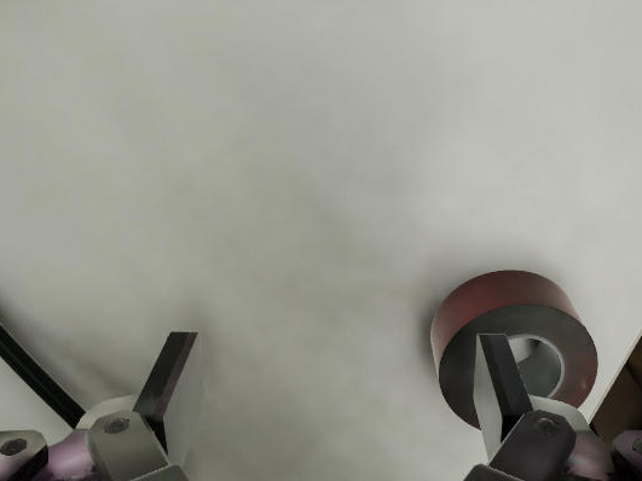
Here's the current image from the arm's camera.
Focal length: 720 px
To be in line with the black power cable seen at (40,384), the fingertips should slide four inches left.
The vertical component of pixel (163,115)'s offset from the gripper axis, in the wrist image, is two inches up.
Aligning the TCP with pixel (165,285) requires a shift to the left.
To center on pixel (163,115), the arm must translate left.
